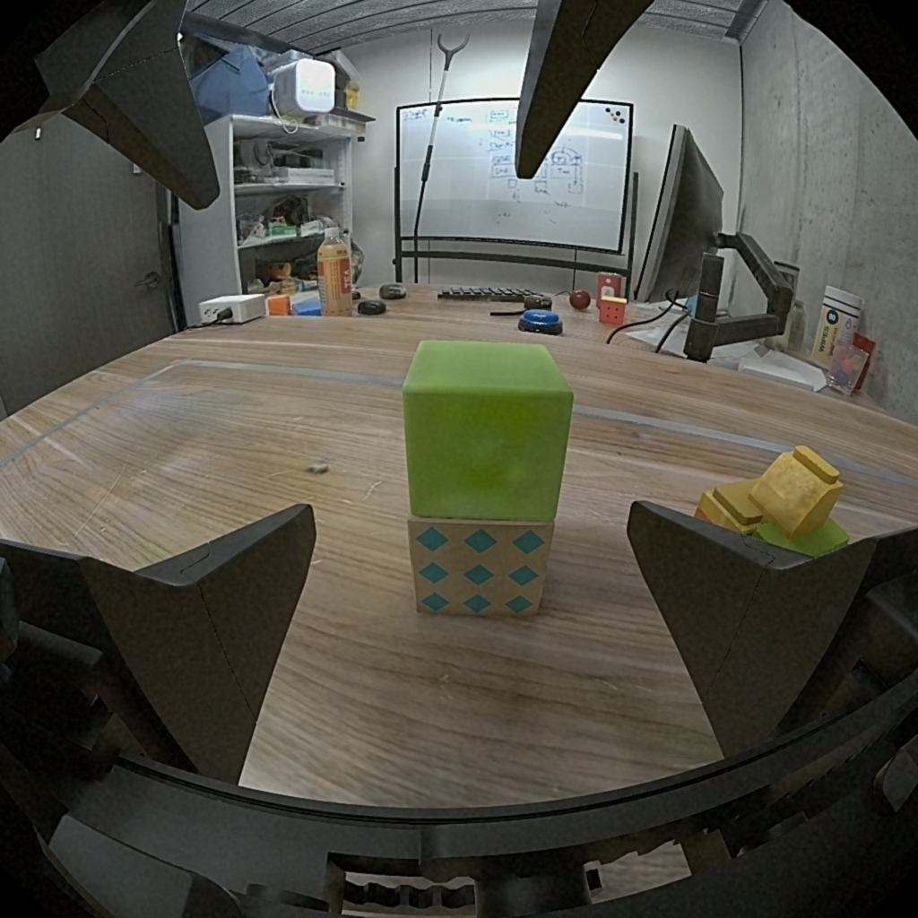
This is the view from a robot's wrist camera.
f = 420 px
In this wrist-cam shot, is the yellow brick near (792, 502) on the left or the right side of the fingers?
right

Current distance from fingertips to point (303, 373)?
40.3 centimetres

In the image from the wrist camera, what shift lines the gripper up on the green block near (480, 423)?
0.4 centimetres right and 1.9 centimetres up

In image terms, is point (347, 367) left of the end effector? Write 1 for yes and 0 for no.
1

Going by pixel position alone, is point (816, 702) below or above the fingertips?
below

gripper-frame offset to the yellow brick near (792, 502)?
14.4 centimetres right, 1.3 centimetres down and 2.7 centimetres forward

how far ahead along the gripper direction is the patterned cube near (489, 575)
4.3 centimetres

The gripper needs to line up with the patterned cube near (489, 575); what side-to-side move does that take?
0.9 centimetres right

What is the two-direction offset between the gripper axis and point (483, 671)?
0.6 centimetres right and 8.1 centimetres down

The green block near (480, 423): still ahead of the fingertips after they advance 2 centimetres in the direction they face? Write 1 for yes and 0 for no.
1

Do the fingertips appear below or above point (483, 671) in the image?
above

